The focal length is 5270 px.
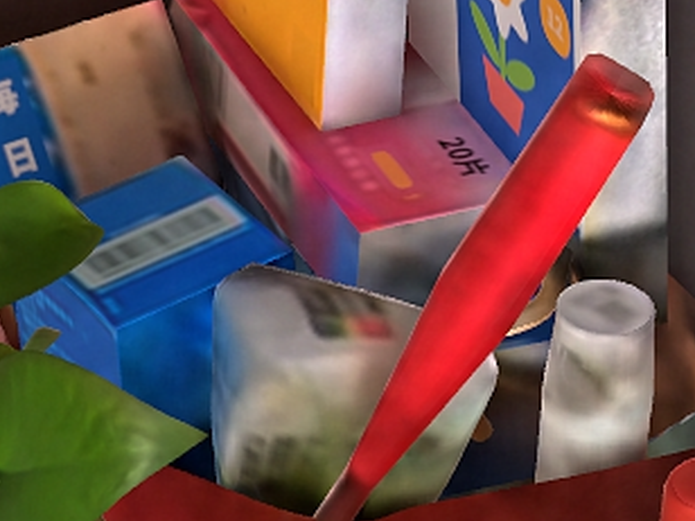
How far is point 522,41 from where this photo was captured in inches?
53.66

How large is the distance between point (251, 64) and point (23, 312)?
0.106m

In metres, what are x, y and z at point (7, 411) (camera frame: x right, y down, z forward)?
(-0.074, 0.033, 1.146)

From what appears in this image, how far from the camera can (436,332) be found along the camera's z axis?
1.269 metres

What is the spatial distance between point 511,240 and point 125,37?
230 millimetres

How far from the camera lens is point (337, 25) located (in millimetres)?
1388

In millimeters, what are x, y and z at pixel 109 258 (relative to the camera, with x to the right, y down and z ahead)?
(-61, -1, 1351)

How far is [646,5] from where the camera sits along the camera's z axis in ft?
4.352

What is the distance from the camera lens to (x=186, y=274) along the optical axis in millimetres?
1344

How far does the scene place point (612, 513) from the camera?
135.2cm

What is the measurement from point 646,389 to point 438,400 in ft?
0.285

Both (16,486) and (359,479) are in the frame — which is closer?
(16,486)

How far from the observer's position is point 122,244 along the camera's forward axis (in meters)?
1.355

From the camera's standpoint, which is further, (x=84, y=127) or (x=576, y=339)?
(x=84, y=127)

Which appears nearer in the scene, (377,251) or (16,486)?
(16,486)

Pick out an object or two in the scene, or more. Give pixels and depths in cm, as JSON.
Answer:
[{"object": "translucent white container", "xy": [614, 377], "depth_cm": 134.1}]

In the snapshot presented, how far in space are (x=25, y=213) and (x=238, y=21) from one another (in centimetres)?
20.0

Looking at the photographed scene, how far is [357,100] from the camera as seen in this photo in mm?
1405
